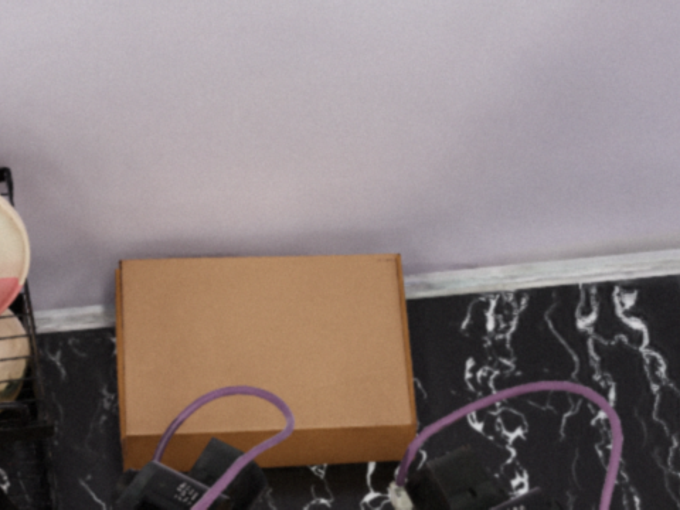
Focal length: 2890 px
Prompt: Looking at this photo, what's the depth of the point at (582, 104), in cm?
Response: 257 centimeters

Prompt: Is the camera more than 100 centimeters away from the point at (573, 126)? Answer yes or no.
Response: Yes

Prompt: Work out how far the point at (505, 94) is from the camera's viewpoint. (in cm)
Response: 254 centimeters

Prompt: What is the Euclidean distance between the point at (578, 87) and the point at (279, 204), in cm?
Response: 30 centimeters

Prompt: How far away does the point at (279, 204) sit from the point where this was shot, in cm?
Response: 263 centimeters

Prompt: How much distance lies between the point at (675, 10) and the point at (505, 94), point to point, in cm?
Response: 17 centimeters

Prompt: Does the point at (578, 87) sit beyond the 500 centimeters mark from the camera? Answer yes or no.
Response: No

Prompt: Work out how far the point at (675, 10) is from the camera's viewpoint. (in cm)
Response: 247 centimeters

